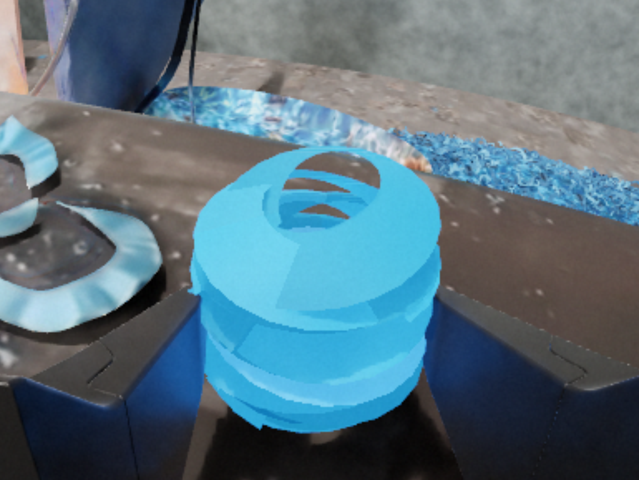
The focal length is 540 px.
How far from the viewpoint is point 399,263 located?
0.087 meters

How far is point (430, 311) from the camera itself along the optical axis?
0.327ft

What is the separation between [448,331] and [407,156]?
0.737 meters

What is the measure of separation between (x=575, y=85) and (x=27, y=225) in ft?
4.925

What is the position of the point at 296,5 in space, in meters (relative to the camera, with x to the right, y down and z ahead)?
(-0.054, -0.625, 1.355)

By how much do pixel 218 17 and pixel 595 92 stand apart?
108.0 cm

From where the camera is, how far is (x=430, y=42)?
4.467ft

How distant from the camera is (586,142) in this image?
1.309 m

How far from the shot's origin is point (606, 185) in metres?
1.119

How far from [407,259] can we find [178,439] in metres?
0.047

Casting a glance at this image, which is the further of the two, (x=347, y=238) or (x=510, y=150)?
(x=510, y=150)

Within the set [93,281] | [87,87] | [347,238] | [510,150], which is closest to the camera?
[347,238]

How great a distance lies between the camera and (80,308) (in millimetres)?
137

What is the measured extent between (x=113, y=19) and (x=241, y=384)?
2.323 feet

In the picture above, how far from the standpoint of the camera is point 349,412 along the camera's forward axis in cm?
10.0

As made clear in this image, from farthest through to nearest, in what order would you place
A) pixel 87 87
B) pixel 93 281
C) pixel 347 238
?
pixel 87 87
pixel 93 281
pixel 347 238

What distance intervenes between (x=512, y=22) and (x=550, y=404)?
4.691 feet

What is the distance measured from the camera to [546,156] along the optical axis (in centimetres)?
122.2

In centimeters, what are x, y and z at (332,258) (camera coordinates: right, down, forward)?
(0.2, 0.3, 8.5)

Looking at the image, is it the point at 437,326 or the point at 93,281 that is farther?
the point at 93,281

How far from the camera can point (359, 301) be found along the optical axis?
0.083 m

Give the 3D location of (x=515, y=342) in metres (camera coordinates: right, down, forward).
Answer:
(0.030, 0.015, 0.077)
